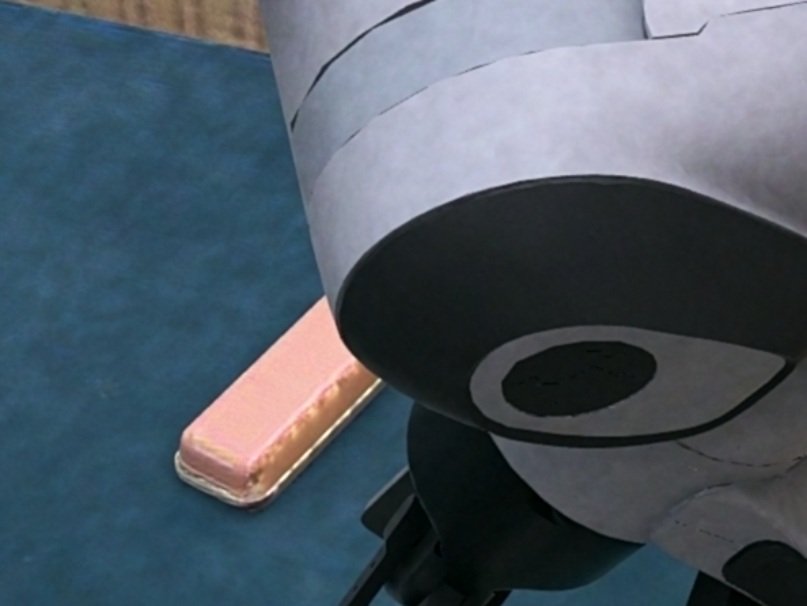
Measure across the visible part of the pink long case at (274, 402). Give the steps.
True span: about 4.7 cm
Edges: (245, 372), (314, 444)
Span in the image = sqrt((314 - 245)^2 + (444 - 372)^2) = 100 px
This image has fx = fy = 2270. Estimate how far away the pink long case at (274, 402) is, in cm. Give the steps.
Depth = focal length * true span / span in the image = 2270 * 4.7 / 100 = 106.7 cm
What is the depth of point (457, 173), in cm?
44.3
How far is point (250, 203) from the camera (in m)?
1.17
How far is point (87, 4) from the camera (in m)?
2.06
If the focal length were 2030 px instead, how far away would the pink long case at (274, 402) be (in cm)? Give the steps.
Depth = focal length * true span / span in the image = 2030 * 4.7 / 100 = 95.4 cm
